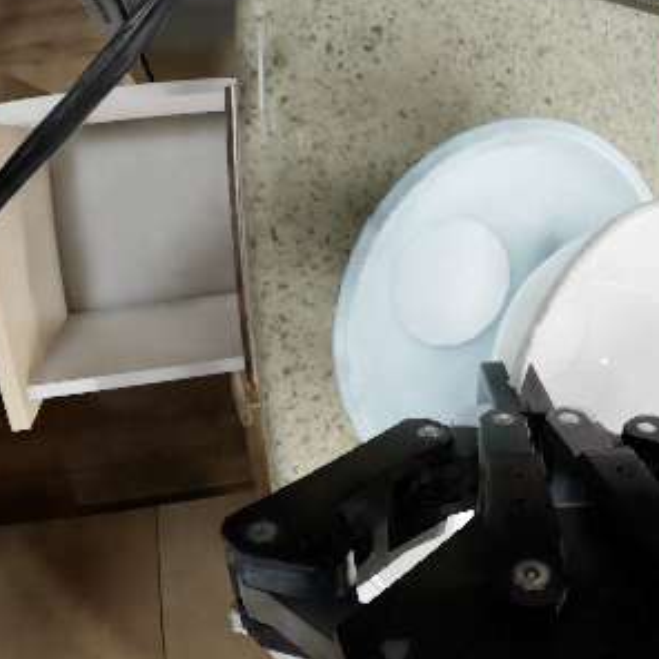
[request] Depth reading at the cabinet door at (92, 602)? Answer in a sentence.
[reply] The camera is 864 millimetres from the cabinet door at (92, 602).
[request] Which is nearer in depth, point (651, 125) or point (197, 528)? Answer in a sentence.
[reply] Point (651, 125) is closer.
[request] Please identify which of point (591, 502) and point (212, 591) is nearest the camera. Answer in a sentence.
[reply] Point (591, 502) is closer to the camera.
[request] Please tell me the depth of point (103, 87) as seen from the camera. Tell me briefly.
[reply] About 128 millimetres from the camera.
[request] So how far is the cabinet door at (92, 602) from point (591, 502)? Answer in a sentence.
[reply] The distance is about 1013 millimetres.
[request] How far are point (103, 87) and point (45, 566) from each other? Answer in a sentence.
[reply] It's about 1099 millimetres.
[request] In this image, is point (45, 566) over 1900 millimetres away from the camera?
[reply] No
